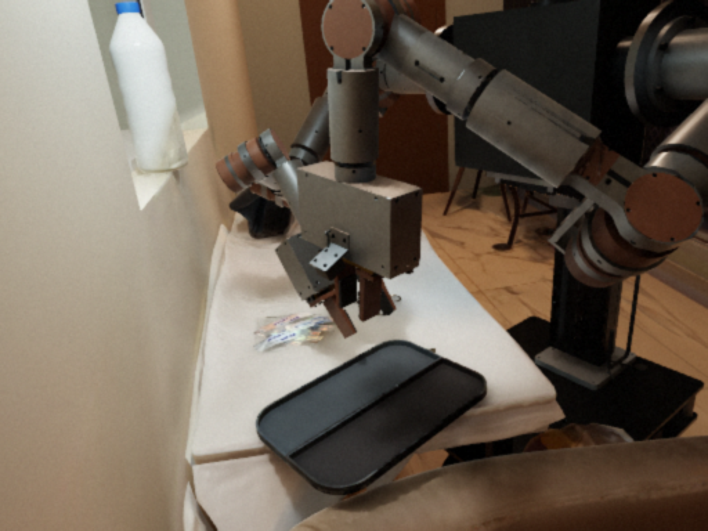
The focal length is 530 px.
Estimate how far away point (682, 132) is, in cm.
50.0
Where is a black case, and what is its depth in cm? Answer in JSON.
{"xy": [375, 421], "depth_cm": 63.8}
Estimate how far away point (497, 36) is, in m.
0.903
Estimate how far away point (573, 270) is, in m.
0.551
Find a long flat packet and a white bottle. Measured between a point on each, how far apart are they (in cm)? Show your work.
Long flat packet: pixel (281, 336), depth ≈ 83.6 cm
White bottle: pixel (154, 147), depth ≈ 80.3 cm
Gap in the image plane ≈ 34.9 cm
Depth gap = 83.6 − 80.3 = 3.3 cm
Total distance = √(gap in the image plane² + depth gap²) = √(34.9² + 3.3²) = 35.1 cm
